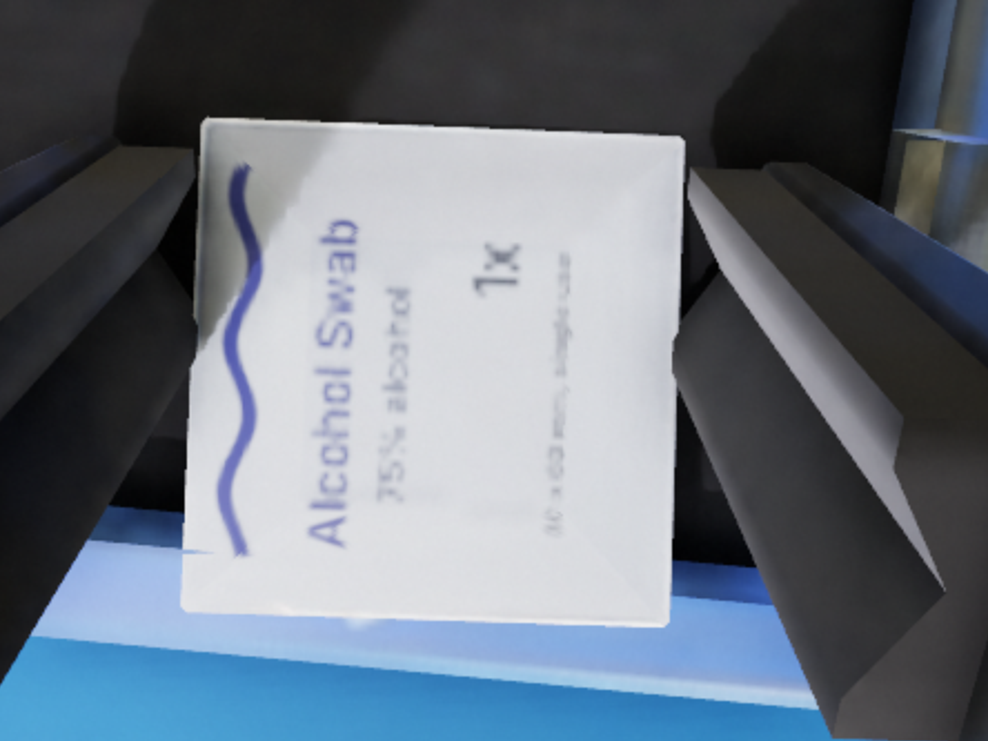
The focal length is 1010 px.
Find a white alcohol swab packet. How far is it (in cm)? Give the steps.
Location: (512, 357)
Opposite edges: (424, 620), (444, 127)
Apparent size = √((444 - 424)² + (620 - 127)²) = 493 px
Physical size ≈ 5.2 cm
Depth = focal length · physical size / apparent size = 1010 · 5.2 / 493 = 10.7 cm
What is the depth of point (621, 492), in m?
0.106
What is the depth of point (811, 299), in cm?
6.8
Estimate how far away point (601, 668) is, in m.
0.108
